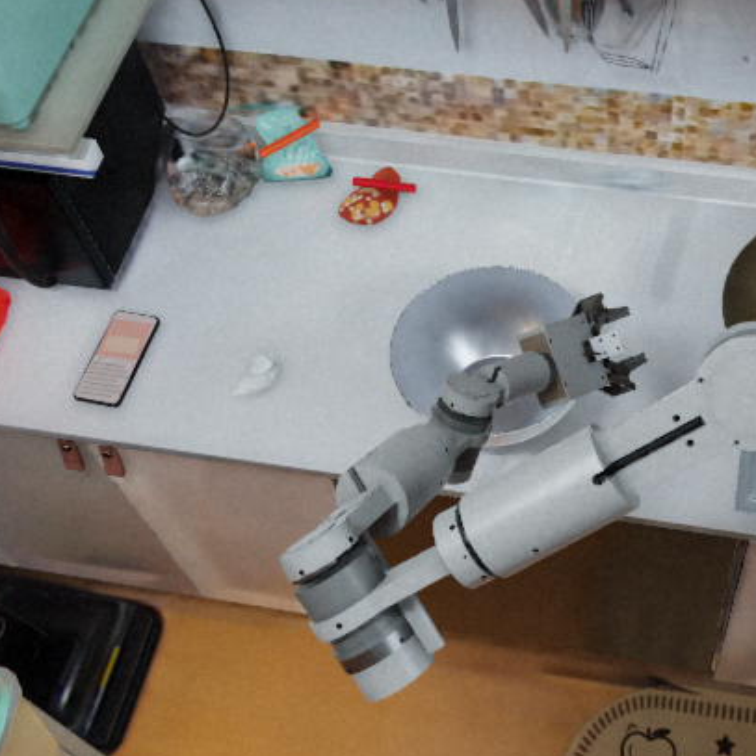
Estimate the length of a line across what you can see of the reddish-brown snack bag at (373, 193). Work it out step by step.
True span: about 12.2 cm
Edge pixels: (345, 221), (397, 172)
Span in pixels = sqrt((397 - 345)^2 + (221 - 172)^2) = 71 px
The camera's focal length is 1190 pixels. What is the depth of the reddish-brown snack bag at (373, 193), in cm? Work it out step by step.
Depth = focal length * true span / span in pixels = 1190 * 12.2 / 71 = 204.5 cm
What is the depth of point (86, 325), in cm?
184.2
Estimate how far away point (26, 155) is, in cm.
162.7
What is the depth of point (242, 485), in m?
1.823
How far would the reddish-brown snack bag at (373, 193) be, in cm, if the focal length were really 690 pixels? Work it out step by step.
Depth = focal length * true span / span in pixels = 690 * 12.2 / 71 = 118.6 cm
